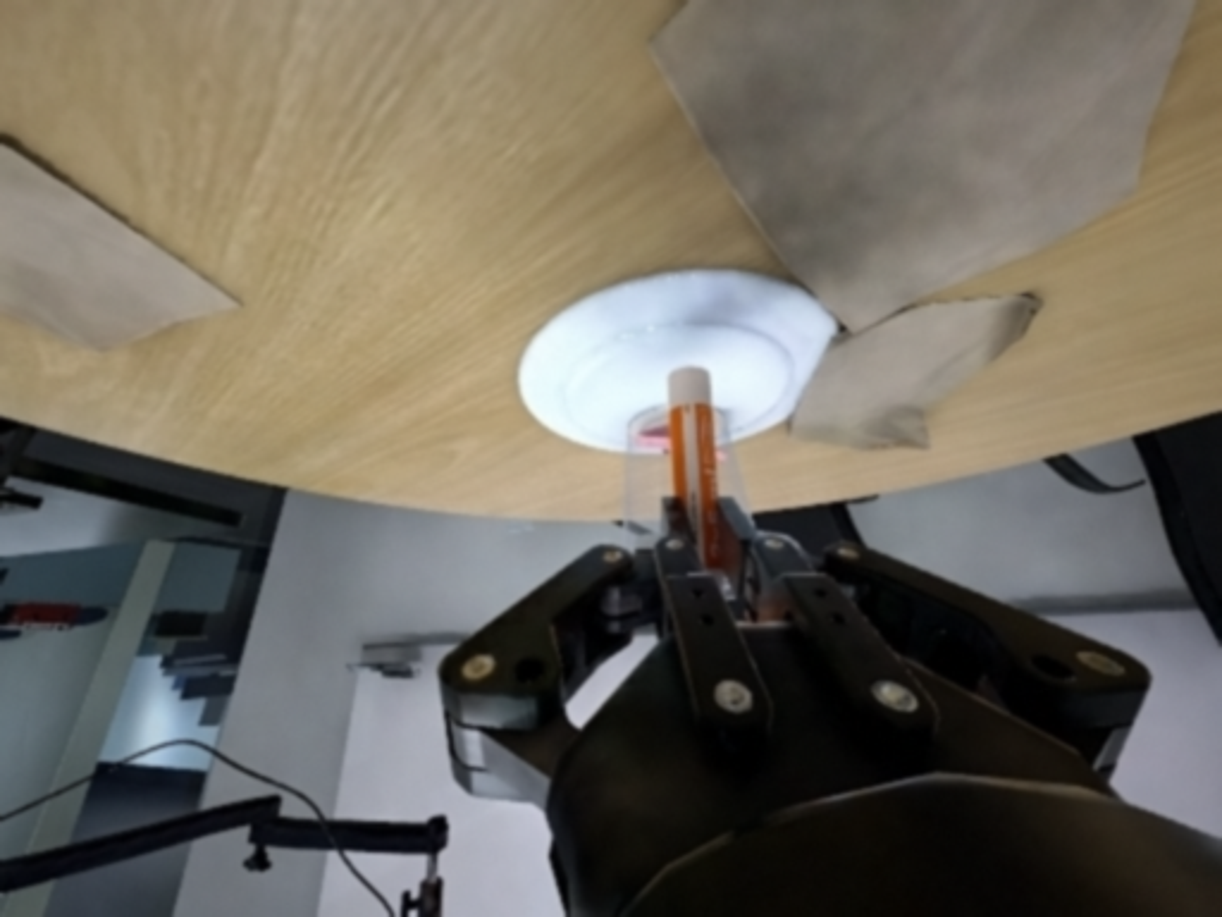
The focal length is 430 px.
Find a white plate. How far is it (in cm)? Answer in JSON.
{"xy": [621, 342], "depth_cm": 21.2}
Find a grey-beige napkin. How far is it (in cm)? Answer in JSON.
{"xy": [75, 287], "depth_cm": 17.6}
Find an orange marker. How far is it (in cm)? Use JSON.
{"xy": [695, 438], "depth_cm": 16.8}
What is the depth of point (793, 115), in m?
0.128
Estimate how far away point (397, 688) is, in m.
1.482
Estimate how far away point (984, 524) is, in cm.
103.9
